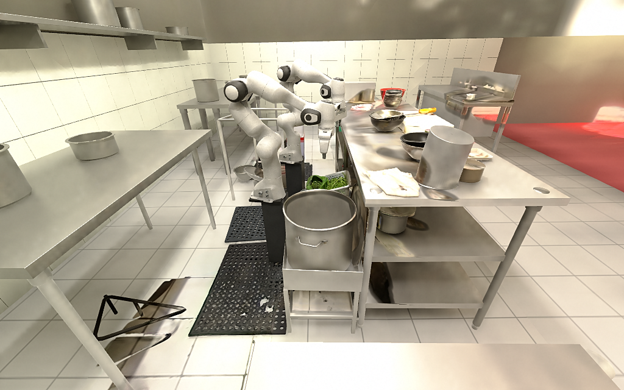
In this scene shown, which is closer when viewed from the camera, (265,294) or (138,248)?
(265,294)

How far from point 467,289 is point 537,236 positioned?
122.5 cm

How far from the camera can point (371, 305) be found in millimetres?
1316

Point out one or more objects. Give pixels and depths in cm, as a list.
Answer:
- white towel (403, 181): 101.7 cm
- steel mixing bowl (380, 125): 165.0 cm
- large steel stock pot (323, 222): 146.5 cm
- upturned steel pot (439, 144): 92.3 cm
- black rubber floor mat (267, 278): 171.1 cm

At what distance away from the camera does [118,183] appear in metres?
1.079

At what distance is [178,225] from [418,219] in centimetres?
196.7

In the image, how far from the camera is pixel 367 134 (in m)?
1.652

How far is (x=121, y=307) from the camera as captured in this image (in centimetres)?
154.4

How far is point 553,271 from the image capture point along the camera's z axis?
5.742 feet

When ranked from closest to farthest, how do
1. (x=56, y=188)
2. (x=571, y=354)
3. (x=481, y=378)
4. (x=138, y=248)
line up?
(x=481, y=378)
(x=571, y=354)
(x=56, y=188)
(x=138, y=248)

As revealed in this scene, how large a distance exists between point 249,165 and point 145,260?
4.911ft

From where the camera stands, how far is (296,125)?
6.528 ft

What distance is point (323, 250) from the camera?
114.0 centimetres

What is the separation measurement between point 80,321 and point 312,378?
2.859 feet

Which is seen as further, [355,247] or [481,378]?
[355,247]

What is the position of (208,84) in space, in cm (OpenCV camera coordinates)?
(-112.1, -120.0, 275.5)

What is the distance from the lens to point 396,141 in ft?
5.032

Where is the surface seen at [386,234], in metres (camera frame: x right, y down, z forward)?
(0.377, 0.203, 1.292)
